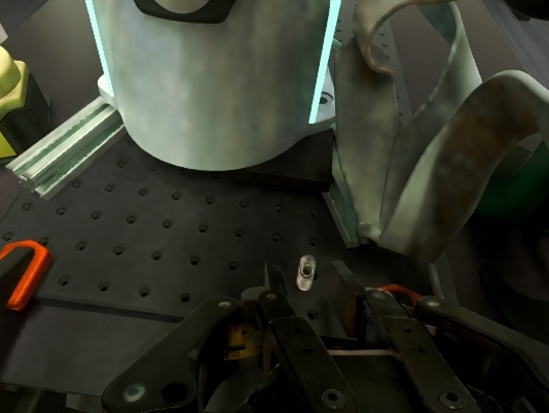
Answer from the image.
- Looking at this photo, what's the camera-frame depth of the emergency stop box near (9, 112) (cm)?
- I'd say 23.7 centimetres.
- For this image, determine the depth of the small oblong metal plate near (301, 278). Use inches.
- I'd say 7.8 inches.
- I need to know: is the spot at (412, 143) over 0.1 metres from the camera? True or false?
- true
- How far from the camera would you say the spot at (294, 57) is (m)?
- Close to 0.189 metres.
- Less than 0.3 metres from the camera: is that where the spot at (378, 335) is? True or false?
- true
